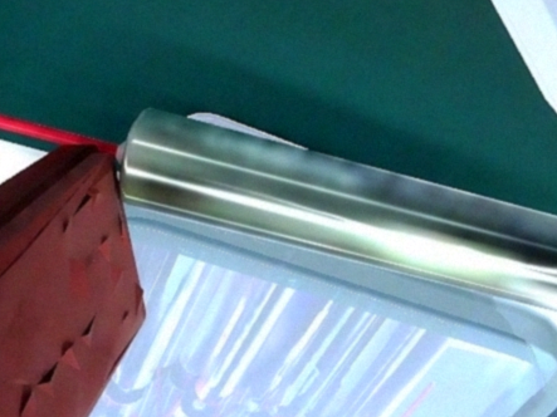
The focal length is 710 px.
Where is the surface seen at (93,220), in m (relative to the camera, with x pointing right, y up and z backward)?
(-0.018, -0.001, -0.075)

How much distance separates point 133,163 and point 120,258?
11 mm

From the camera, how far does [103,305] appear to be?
0.076 meters

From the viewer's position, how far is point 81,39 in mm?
187

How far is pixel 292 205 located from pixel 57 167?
0.023 m

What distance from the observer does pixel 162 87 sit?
19.3 centimetres

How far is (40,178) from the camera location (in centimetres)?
7.2

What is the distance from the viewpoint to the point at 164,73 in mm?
191

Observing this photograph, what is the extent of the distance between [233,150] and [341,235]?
15 mm

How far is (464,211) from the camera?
0.078 m

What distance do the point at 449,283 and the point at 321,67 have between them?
0.113 metres

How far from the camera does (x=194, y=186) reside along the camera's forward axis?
0.078 m

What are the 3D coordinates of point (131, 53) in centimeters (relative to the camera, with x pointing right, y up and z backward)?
(-3.5, 3.8, -18.8)

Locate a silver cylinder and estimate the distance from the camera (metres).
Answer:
(252, 186), 0.078 metres

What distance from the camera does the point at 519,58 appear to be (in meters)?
0.175
